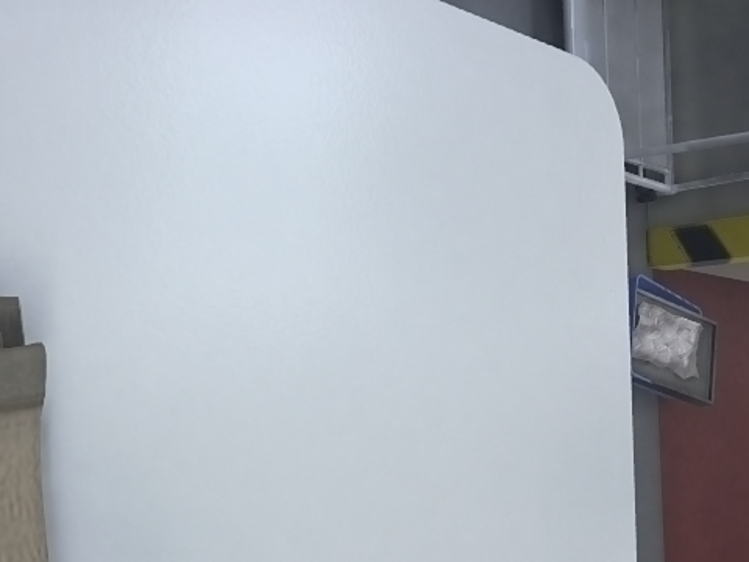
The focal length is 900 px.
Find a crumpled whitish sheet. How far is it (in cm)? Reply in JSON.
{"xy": [657, 342], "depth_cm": 187.4}
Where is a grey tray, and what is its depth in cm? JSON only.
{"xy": [663, 377], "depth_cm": 188.1}
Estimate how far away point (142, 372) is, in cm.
26.5
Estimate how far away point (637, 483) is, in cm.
193.4
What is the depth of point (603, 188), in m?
0.430
